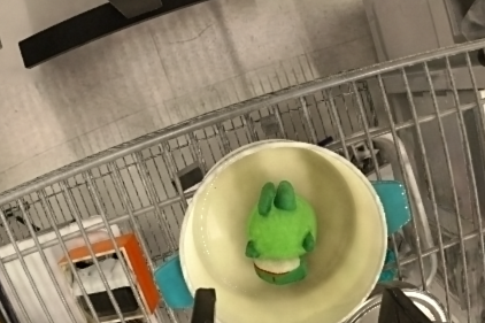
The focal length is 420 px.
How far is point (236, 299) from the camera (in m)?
0.30
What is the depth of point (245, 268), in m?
0.31
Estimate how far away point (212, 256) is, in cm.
30.4
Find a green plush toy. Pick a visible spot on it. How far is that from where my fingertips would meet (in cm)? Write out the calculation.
Where the fingertips would meet: at (297, 303), depth ≈ 16.9 cm
Green plush toy: at (291, 224), depth ≈ 26.2 cm
Ahead = object depth - fingertip depth = 26.2 - 16.9 = 9.3 cm
Right of the fingertips ≈ 1.2 cm
Down from the fingertips ≈ -3.1 cm
Distance = √(ahead² + right² + down²) = √(9.3² + 1.2² + (-3.1)²) = 9.9 cm
